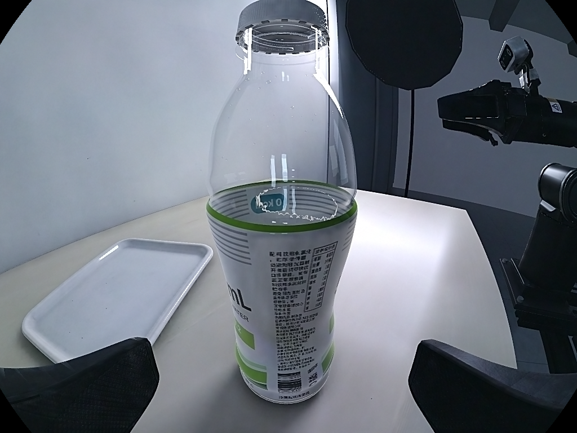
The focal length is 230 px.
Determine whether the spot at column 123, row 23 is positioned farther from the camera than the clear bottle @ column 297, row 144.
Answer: yes
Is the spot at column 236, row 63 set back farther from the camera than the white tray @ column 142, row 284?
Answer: yes
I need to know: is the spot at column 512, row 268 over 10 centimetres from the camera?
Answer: yes
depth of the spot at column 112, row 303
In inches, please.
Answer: 7.9
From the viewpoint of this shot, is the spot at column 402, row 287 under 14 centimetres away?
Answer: no
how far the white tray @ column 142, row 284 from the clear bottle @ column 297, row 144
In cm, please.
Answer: 27.8
